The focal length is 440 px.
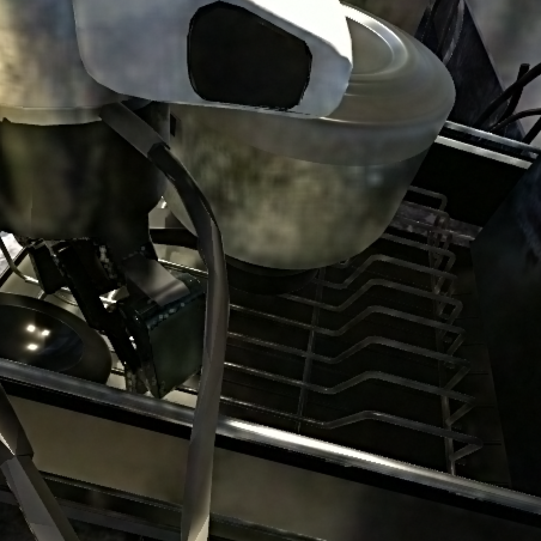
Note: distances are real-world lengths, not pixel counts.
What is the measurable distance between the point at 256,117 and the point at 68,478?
192 millimetres

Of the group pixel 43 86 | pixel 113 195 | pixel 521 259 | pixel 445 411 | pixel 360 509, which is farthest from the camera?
pixel 521 259

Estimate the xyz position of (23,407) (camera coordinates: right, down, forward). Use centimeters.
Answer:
(-8.8, 4.9, 15.8)

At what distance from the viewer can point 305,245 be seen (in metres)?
0.234

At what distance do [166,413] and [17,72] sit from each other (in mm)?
105

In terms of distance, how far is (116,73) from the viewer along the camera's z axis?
0.105m

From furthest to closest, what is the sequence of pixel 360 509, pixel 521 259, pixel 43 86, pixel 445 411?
1. pixel 521 259
2. pixel 445 411
3. pixel 360 509
4. pixel 43 86

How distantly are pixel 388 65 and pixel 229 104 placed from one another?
0.139m

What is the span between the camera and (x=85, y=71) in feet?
0.343

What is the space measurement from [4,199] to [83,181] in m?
0.025

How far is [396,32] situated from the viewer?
24.6 centimetres

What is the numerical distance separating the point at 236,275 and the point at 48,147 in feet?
0.620

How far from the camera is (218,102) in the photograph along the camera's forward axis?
117mm

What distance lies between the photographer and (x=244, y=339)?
0.952ft

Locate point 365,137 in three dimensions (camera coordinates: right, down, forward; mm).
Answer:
(41, -57, 186)

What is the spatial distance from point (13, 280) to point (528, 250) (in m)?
0.372

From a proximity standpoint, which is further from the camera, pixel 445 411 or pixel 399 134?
pixel 445 411

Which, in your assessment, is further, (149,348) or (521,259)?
(521,259)

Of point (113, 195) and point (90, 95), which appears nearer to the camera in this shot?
point (90, 95)

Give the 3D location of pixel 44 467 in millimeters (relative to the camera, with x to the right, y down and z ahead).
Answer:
(-103, 90, 202)

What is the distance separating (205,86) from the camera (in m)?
0.112

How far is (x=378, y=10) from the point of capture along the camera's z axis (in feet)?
1.903

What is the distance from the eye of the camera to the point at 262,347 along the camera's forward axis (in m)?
0.347
